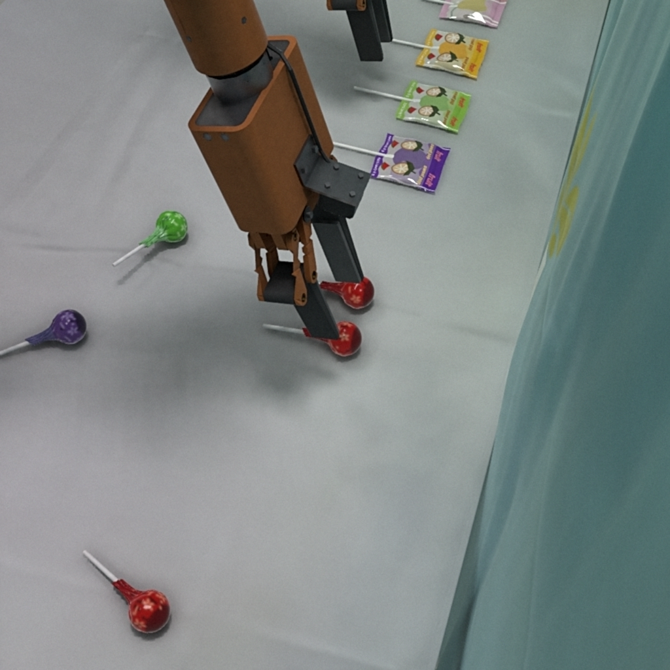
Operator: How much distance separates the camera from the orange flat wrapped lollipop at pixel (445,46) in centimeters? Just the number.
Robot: 90.6
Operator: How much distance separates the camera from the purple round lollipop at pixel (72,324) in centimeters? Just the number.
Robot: 69.5
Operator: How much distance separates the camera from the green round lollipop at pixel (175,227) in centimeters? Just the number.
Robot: 75.2
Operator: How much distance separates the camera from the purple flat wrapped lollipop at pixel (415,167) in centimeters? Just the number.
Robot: 81.3
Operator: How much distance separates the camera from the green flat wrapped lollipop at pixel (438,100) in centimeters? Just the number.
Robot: 86.0
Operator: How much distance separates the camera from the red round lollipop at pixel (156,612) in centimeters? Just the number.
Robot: 57.5
